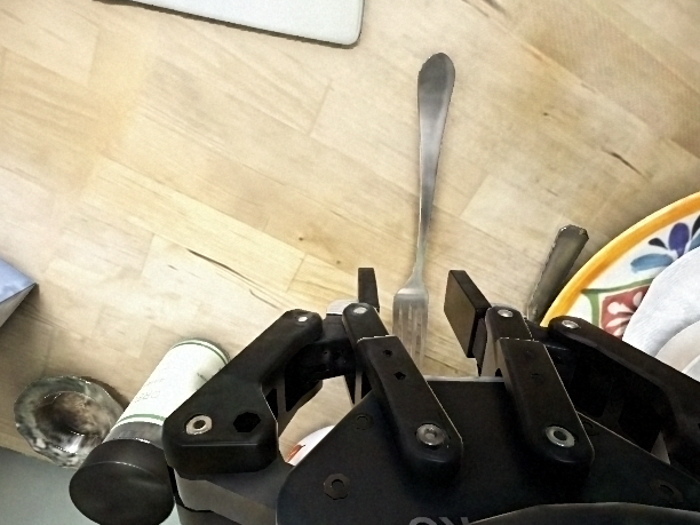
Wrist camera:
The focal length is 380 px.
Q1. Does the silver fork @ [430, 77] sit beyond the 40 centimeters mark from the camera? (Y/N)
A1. N

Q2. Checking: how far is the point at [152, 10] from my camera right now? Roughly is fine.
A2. 20 centimeters

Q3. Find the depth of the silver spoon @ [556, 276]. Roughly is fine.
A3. 26 centimeters

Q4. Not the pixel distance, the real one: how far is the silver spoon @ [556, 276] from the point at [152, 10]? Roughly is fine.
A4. 29 centimeters

